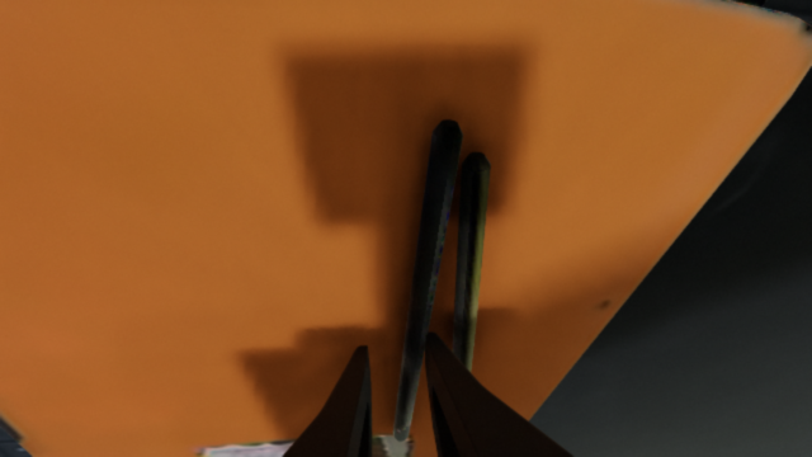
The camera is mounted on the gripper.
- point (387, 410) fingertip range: 44mm.
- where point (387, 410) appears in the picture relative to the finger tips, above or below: Below.
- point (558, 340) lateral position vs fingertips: 55mm right.
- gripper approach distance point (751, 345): 91mm.
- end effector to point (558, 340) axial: 5mm.
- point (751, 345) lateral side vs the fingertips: Right.
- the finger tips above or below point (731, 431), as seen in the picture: Above.
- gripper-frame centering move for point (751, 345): 255mm right; 103mm down.
